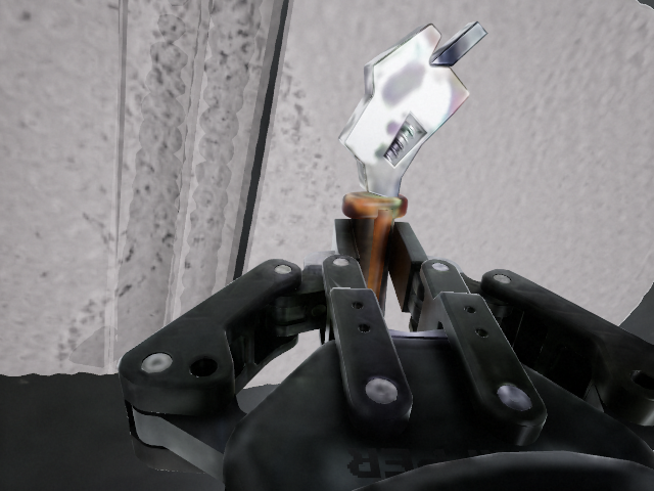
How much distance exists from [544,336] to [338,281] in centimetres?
6.4

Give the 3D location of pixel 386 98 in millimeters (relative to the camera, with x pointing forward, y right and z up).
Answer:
(150, 22, 54)

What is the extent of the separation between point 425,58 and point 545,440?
0.127 meters

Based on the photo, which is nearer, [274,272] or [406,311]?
[274,272]

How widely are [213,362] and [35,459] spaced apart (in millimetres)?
201

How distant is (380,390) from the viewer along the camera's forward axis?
0.077 metres

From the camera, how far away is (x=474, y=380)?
82mm

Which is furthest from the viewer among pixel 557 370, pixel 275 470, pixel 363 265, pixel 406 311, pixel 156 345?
pixel 363 265

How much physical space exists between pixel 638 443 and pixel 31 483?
27.6 cm

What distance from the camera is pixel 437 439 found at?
0.075 meters

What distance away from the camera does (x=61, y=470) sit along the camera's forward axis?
0.721ft

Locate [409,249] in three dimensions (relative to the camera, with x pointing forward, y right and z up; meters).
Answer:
(0.148, 0.030, -0.001)

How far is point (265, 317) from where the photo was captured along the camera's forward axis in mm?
134

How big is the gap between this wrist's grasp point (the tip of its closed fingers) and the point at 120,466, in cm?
19.2

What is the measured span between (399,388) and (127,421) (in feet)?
0.648

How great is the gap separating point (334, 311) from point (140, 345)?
4.4cm

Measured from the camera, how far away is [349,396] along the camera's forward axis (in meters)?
0.076

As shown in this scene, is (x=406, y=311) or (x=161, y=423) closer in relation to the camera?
(x=161, y=423)

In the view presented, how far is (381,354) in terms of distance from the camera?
85 millimetres

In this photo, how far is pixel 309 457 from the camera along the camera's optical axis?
0.070m

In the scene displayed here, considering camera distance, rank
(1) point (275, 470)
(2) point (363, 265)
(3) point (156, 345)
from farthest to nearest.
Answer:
(2) point (363, 265)
(3) point (156, 345)
(1) point (275, 470)

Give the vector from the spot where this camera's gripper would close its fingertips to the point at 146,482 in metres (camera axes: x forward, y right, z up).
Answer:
(0.062, -0.124, -0.140)

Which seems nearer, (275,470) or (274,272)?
(275,470)

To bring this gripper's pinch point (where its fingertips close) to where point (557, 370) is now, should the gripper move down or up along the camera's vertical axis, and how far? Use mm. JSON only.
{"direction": "down", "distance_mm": 38}

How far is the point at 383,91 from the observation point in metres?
0.149

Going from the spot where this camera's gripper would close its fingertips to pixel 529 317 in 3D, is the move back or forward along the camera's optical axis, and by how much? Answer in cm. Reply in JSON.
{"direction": "back", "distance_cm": 5.1}

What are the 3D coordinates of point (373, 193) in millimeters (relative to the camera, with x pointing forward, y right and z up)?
(164, 19, 21)
